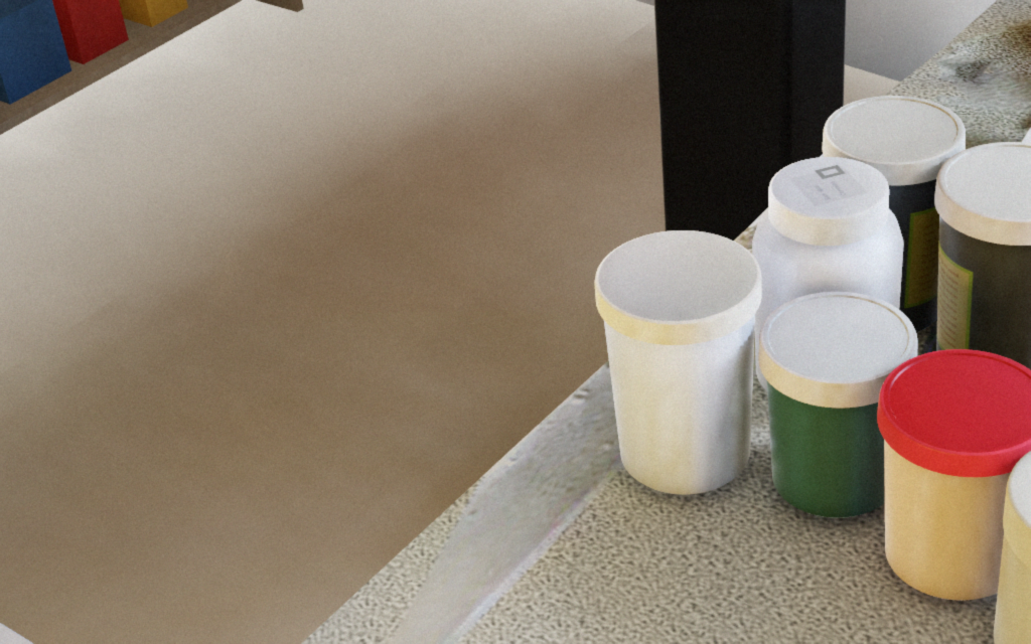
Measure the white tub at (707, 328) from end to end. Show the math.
True size ≈ 15.1 cm
Endpoints: (678, 230), (678, 494)
Size in pixels = 494 - 230 = 264 px
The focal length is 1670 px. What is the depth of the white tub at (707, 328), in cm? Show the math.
Depth = focal length · true size / size in pixels = 1670 · 15.1 / 264 = 95.5 cm
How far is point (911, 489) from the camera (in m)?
0.847
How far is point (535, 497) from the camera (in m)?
0.978
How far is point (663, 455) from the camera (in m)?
0.948
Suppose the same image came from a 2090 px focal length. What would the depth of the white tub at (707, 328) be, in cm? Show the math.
Depth = focal length · true size / size in pixels = 2090 · 15.1 / 264 = 119.5 cm
